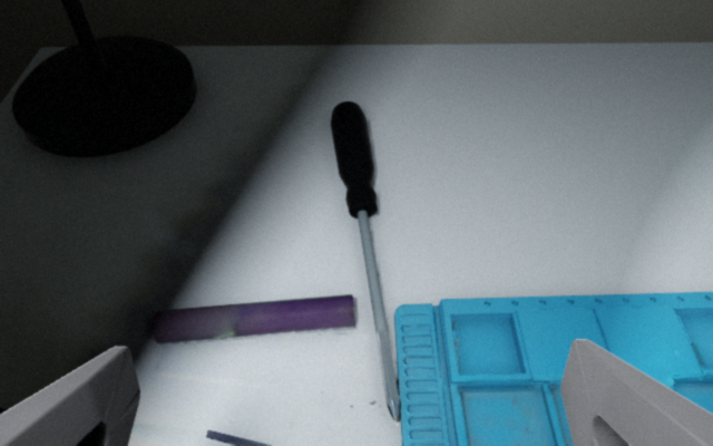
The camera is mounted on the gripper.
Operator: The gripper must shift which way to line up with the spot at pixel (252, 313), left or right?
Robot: Left!
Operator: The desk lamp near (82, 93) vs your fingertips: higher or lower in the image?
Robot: In the image, the desk lamp near (82, 93) appears higher than the fingertips.
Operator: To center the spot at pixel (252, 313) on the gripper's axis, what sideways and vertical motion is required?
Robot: The alignment correction needed for the spot at pixel (252, 313) in the gripper's frame is 5.4 cm to the left and 10.2 cm down.
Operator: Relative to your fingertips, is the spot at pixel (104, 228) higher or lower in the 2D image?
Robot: In the 2D image, the spot at pixel (104, 228) appears higher than the fingertips.
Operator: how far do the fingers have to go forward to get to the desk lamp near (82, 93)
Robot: About 31.7 cm, forward only.
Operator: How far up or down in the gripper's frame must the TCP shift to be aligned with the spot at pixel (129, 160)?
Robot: For the arm to point straight at the spot at pixel (129, 160), its up/down shift in the gripper's frame is 7.3 cm down.
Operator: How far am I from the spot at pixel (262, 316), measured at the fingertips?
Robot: Around 18.4 cm to the spot at pixel (262, 316).
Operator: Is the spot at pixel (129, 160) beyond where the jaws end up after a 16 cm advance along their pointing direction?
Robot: yes
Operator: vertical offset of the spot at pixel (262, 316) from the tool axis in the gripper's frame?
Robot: The gripper's vertical error to the spot at pixel (262, 316), expressed in its own frame, is 10.3 cm down.
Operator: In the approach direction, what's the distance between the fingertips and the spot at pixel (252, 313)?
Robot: Close to 14.5 cm.
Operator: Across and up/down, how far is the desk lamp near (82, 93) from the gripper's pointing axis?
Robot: Go 20.2 cm to the left and 3.4 cm down.
